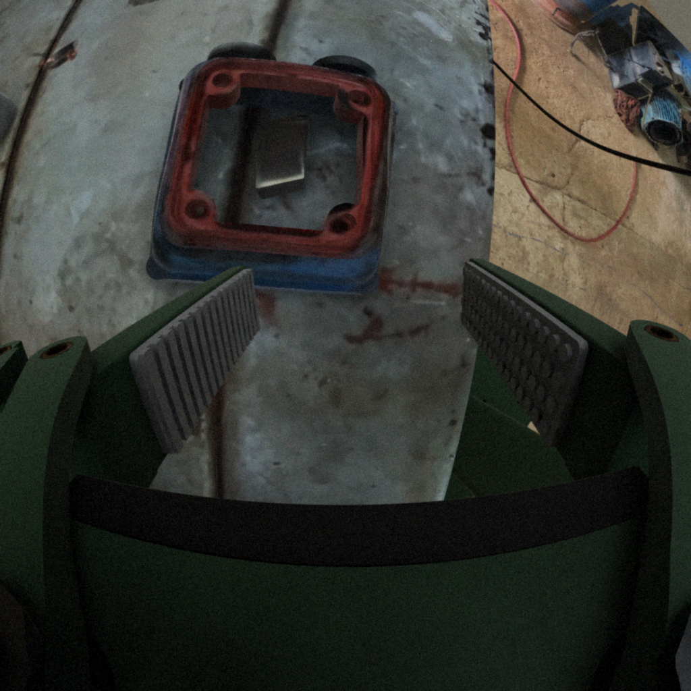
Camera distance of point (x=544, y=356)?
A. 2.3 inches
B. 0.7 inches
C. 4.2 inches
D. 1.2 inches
A
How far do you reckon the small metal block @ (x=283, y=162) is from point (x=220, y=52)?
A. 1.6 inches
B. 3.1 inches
B
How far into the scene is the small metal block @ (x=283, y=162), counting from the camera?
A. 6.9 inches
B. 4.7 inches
A
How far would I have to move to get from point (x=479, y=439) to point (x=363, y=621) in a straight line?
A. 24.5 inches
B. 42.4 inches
A
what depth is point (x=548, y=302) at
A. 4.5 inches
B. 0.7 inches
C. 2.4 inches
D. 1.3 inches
C
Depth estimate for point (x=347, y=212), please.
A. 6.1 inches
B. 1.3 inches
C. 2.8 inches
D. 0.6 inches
A
